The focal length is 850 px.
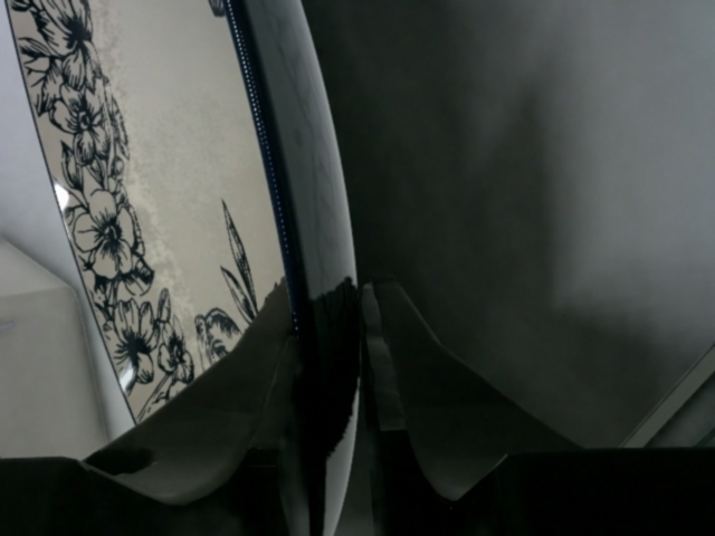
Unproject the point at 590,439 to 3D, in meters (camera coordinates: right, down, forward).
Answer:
(0.039, 0.029, 0.143)

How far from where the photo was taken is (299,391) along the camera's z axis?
0.107 m

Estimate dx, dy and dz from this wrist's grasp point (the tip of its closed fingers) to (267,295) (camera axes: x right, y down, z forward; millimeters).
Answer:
(-14, 5, 32)

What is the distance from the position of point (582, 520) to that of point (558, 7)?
0.107 metres

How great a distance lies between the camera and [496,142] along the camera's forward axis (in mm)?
143

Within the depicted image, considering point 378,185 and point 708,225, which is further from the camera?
point 378,185

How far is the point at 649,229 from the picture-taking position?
12.2cm

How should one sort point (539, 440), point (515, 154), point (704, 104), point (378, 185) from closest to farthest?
1. point (539, 440)
2. point (704, 104)
3. point (515, 154)
4. point (378, 185)

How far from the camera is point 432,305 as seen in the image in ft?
0.557

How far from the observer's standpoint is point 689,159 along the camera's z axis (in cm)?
11.4

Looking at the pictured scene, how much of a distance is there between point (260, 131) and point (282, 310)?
0.031 meters

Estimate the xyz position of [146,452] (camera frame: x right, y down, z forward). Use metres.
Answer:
(-0.019, 0.017, 0.077)

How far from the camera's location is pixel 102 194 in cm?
28.9

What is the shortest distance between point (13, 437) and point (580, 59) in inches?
13.24

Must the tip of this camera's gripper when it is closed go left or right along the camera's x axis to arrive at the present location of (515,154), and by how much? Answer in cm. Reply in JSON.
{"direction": "right", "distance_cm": 3.0}

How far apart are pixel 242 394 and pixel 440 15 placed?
0.083m

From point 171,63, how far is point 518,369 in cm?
10.1

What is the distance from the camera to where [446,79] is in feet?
0.491

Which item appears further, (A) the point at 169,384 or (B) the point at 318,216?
(A) the point at 169,384

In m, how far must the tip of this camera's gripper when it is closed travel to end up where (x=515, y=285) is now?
0.032

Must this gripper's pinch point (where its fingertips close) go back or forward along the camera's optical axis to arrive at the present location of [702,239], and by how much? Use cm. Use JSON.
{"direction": "back", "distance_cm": 2.8}

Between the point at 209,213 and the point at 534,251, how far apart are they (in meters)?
0.083

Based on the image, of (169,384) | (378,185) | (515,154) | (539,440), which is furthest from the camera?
(169,384)

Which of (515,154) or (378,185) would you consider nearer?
(515,154)

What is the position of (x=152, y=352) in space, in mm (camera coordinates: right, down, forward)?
(-68, 28, 280)

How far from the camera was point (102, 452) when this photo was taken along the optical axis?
7.8 centimetres

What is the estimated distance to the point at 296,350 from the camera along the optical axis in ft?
0.355
